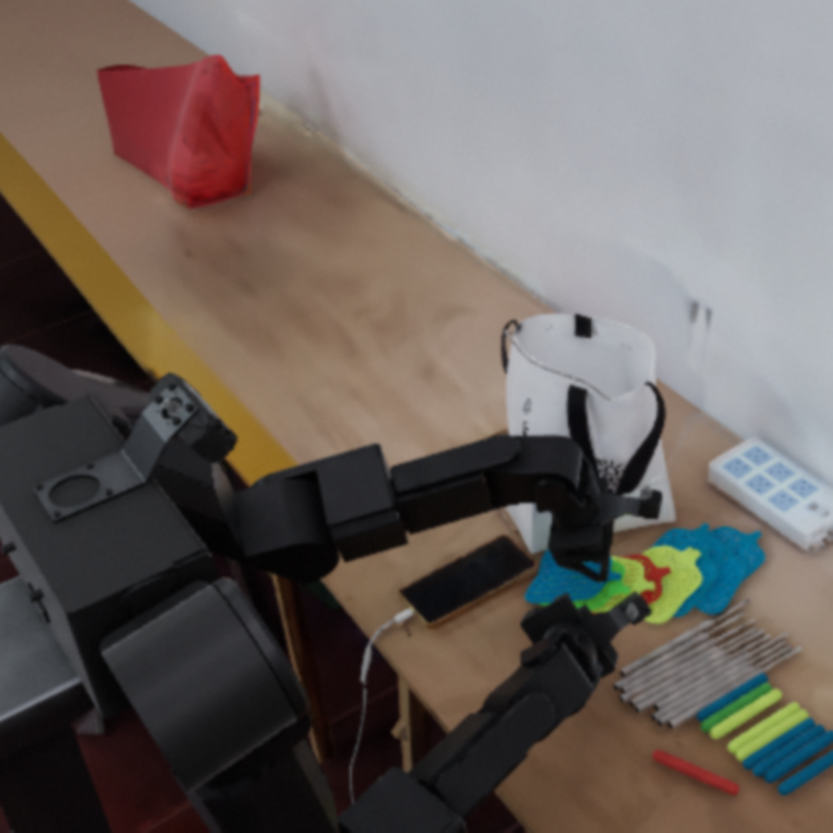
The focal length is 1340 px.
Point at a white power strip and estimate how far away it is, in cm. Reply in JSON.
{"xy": [753, 486], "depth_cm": 182.7}
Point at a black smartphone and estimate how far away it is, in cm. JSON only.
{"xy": [452, 598], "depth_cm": 169.9}
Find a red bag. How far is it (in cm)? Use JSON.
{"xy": [158, 112], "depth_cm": 262.1}
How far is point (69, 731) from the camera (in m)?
1.107
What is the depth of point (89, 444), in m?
1.137
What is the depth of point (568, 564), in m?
1.598
